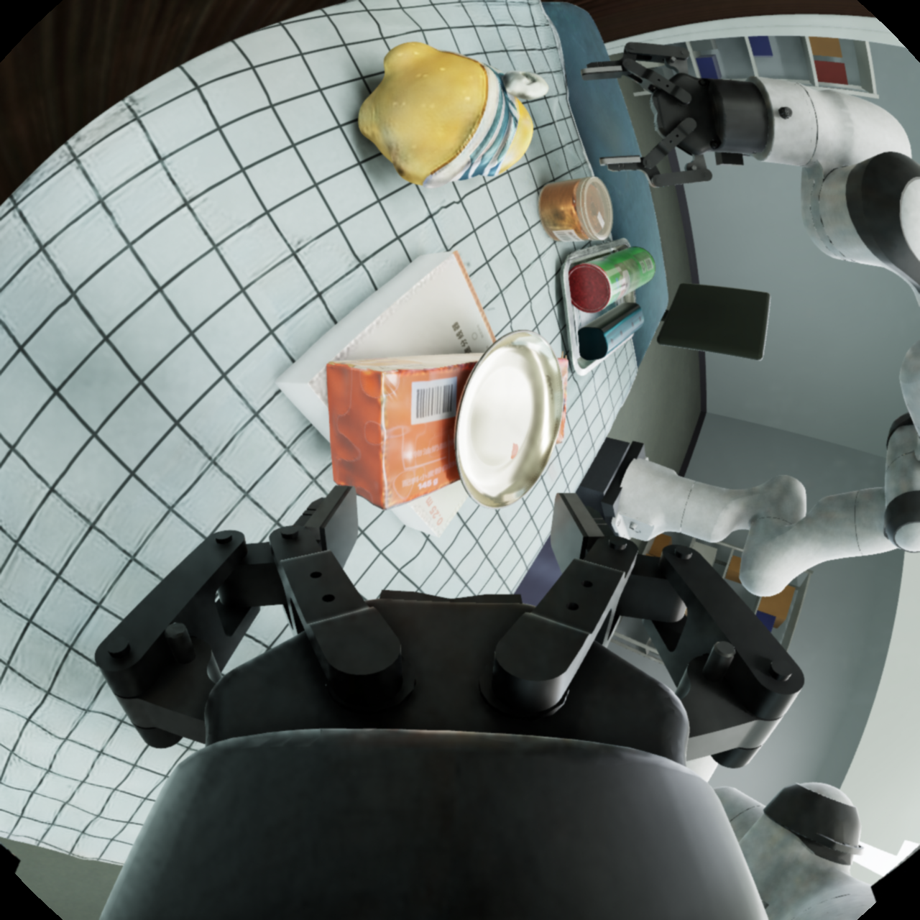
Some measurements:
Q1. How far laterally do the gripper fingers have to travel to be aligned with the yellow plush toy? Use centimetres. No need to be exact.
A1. 1 cm to the left

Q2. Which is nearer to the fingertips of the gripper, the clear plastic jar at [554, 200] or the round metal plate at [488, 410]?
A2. the round metal plate

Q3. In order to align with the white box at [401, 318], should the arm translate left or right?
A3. left

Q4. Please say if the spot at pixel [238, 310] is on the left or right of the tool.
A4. left

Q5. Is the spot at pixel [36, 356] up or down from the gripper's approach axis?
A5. up

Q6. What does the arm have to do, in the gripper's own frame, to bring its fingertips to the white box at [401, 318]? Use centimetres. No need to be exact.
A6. 4 cm to the left, then 8 cm up, then 17 cm forward

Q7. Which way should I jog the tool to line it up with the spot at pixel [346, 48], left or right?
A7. left

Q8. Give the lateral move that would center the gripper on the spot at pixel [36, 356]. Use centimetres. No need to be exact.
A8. 25 cm to the left

